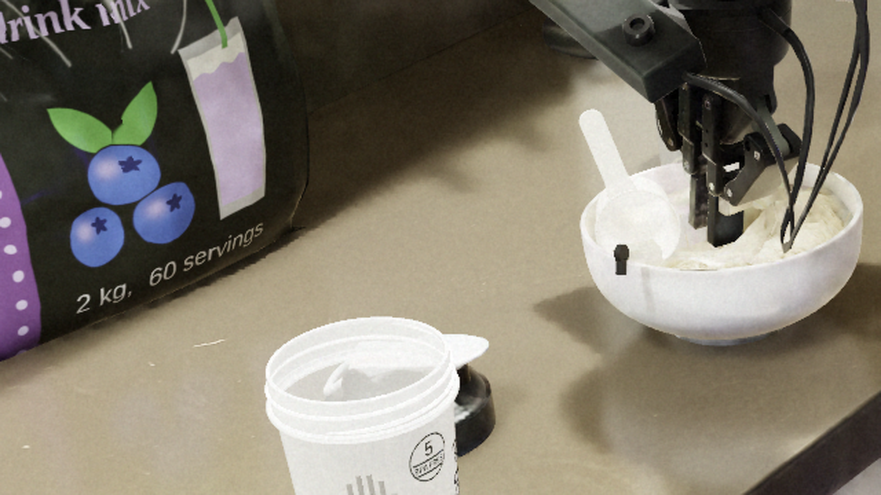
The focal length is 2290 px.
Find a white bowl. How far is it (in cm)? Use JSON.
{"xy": [742, 293], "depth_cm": 127.1}
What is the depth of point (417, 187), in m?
1.61
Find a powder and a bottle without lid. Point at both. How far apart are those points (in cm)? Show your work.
Powder: pixel (760, 228), depth ≈ 135.1 cm
Bottle without lid: pixel (377, 432), depth ≈ 104.8 cm
Difference in the image plane ≈ 23.8 cm
Depth difference = 135.1 - 104.8 = 30.3 cm
Total distance = √(difference in the image plane² + depth difference²) = √(23.8² + 30.3²) = 38.5 cm
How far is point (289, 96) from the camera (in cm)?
150.2
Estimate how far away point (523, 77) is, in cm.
178.6
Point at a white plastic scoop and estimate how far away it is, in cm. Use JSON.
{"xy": [624, 212], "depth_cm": 136.2}
